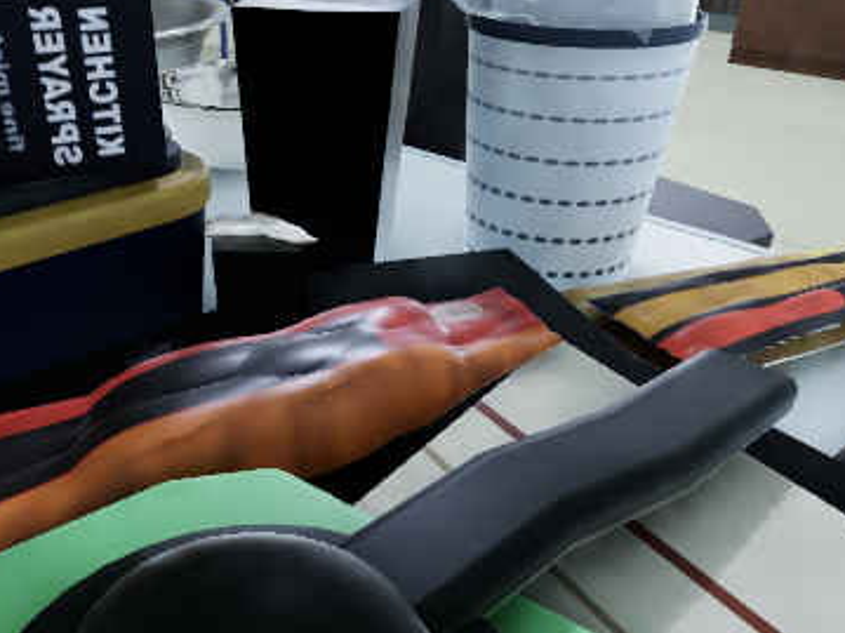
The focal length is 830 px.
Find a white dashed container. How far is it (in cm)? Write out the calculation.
Location: (533, 156)
Opposite edges: (466, 148), (663, 151)
Size in pixels = sqrt((663 - 466)^2 + (151 - 148)^2) = 197 px
True size ≈ 8.0 cm
Depth = focal length * true size / size in pixels = 830 * 8.0 / 197 = 33.7 cm
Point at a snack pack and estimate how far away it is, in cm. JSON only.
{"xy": [763, 304], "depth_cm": 30.7}
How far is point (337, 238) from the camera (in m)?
0.372
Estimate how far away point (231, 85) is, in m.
0.588
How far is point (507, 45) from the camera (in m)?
0.322
